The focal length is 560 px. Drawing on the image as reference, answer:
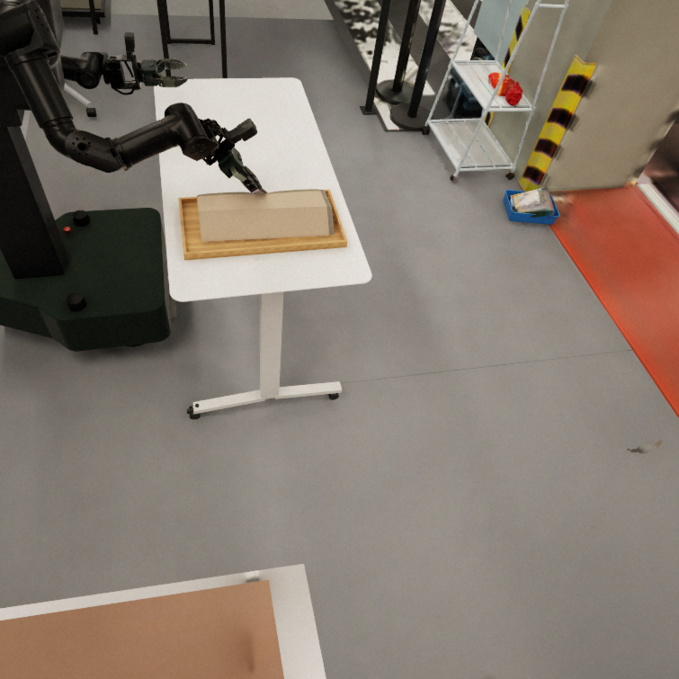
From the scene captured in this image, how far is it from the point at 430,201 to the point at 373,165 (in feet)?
1.47

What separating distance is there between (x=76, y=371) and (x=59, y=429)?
265mm

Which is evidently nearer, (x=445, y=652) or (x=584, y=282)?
(x=445, y=652)

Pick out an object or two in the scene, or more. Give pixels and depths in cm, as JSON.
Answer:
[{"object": "beige towel", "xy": [292, 215], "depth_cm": 174.2}, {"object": "wooden tray wall", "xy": [219, 253], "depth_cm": 167.1}, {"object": "blue bin", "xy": [510, 213], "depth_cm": 322.1}, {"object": "container", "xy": [540, 211], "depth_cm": 317.8}, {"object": "rack", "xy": [472, 139], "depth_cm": 319.9}]

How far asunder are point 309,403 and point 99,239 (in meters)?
1.10

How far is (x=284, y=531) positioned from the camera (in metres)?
1.99

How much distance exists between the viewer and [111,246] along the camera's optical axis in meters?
2.29

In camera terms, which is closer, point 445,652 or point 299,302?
point 445,652

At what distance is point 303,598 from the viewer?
1.86 m

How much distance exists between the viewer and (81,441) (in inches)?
82.92

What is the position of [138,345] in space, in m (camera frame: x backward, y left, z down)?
(-2.371, 0.855, 0.027)

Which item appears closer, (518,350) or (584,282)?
(518,350)

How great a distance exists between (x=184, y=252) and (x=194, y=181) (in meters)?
0.37

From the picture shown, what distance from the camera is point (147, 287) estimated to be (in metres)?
2.18

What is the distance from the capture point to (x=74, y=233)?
2315 mm

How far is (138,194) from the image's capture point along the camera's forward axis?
9.840 ft

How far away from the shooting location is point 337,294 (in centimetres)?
272.7

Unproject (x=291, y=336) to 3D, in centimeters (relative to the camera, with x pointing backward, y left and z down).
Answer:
(-253.2, 21.6, -1.2)
